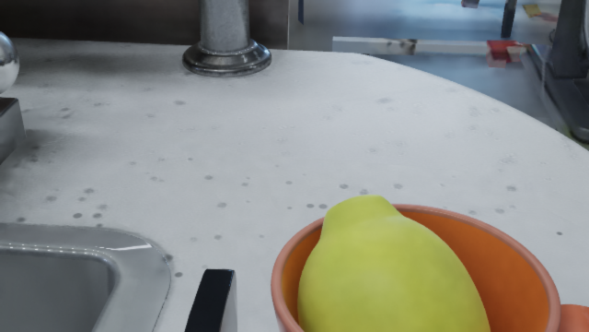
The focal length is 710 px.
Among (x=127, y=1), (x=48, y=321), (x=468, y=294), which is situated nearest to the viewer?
(x=468, y=294)

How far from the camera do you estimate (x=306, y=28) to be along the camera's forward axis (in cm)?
209.9

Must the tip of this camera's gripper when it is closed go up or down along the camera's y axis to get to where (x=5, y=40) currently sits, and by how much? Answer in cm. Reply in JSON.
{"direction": "up", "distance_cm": 7.0}

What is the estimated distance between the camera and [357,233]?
0.476 ft

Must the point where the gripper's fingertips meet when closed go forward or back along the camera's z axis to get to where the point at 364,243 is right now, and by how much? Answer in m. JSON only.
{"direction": "back", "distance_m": 0.026}

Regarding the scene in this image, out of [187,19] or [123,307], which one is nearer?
[123,307]

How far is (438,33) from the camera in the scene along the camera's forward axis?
2064mm

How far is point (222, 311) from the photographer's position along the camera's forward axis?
0.132 metres

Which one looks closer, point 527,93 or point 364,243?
point 364,243

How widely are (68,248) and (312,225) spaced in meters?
0.094

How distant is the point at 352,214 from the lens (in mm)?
150

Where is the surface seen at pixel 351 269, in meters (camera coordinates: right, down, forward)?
(0.011, 0.020, 0.139)

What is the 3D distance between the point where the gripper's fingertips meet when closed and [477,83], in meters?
1.653

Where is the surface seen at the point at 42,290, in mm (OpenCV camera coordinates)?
(-80, 39, 224)

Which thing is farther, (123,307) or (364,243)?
(123,307)

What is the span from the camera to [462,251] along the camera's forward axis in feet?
0.546

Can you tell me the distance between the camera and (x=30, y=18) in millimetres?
383

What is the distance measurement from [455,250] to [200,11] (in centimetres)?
21.3

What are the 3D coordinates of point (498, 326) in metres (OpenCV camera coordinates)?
(0.046, 0.037, 0.161)

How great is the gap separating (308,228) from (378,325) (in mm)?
33

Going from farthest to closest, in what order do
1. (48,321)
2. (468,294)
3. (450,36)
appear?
(450,36), (48,321), (468,294)

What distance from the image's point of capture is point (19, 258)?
0.220m

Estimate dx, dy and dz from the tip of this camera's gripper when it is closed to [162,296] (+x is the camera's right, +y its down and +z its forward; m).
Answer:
(-0.068, 0.011, 0.034)

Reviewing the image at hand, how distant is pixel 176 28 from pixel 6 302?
191mm

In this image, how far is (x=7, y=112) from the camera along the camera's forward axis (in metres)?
0.271

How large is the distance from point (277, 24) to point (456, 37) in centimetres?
176.0
